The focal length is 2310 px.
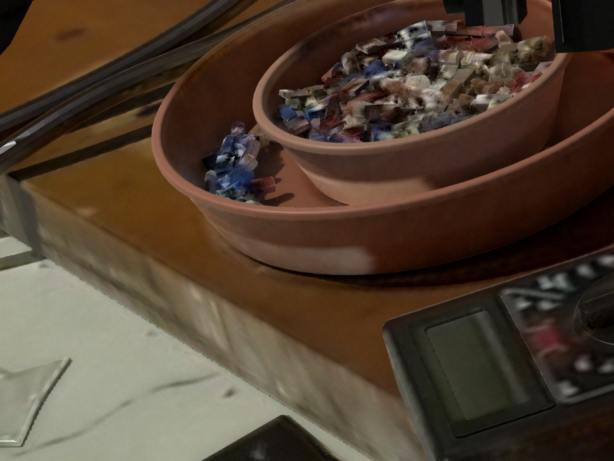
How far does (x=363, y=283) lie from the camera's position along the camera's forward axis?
2.199 feet

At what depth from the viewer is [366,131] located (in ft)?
2.314

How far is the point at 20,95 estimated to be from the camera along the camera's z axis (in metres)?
0.851

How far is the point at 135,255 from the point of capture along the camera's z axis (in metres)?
0.727

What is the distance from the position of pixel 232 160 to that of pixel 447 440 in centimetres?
20.2

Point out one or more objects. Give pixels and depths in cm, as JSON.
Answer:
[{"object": "small blue fragment", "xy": [377, 66], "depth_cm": 72.8}]

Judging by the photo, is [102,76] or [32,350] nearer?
[32,350]

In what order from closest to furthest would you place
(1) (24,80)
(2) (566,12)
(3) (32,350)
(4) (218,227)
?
1. (2) (566,12)
2. (4) (218,227)
3. (3) (32,350)
4. (1) (24,80)

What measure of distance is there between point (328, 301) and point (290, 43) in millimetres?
141

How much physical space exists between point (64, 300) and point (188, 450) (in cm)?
11.6

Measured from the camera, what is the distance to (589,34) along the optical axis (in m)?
0.407

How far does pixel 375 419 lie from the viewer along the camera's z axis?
2.074ft

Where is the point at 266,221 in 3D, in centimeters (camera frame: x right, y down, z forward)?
(-1.2, -0.3, 66.5)

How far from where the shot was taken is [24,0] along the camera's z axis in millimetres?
409

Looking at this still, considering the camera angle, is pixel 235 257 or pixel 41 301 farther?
pixel 41 301

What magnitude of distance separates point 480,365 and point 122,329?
20.4 cm

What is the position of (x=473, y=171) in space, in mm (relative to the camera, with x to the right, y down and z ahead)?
(49, -18, 685)

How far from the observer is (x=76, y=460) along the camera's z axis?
0.688 m
